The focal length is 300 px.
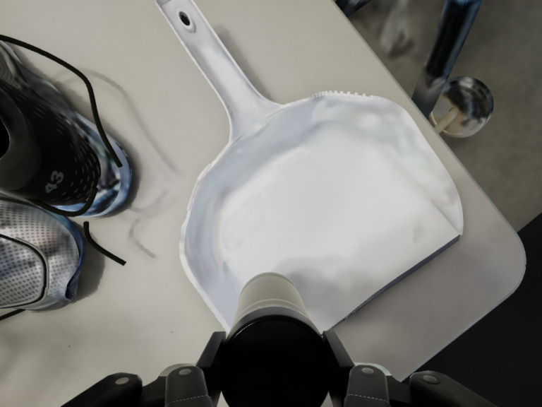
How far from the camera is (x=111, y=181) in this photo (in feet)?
0.878

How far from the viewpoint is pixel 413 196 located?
302 millimetres

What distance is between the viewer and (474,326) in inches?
45.37

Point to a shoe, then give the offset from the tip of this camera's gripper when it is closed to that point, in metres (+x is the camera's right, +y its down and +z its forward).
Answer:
(37, 119), offset (-0.175, -0.134, 0.073)

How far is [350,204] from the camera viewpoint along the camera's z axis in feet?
0.987

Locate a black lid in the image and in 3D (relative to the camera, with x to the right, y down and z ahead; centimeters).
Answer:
[268, 339], at (-0.1, 5.9, 12.9)

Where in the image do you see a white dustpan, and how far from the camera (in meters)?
(310, 177), 0.302 meters

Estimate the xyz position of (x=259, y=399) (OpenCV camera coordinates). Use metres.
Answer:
(-0.005, 0.085, 0.128)

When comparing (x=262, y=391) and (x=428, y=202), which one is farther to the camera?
(x=428, y=202)

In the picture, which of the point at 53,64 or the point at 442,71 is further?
the point at 442,71

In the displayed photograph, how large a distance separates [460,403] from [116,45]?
1.262ft

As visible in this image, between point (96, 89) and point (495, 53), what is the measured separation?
1503 millimetres

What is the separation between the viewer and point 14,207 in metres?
0.271

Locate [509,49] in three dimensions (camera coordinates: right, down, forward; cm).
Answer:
(97.8, -62.8, 120.9)

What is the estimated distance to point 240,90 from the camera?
0.255 meters

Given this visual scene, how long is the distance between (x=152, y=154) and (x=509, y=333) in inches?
57.56

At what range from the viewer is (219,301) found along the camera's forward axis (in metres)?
0.265

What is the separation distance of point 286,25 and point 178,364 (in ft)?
1.064

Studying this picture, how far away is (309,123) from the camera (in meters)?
0.284

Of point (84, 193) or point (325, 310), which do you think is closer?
point (84, 193)
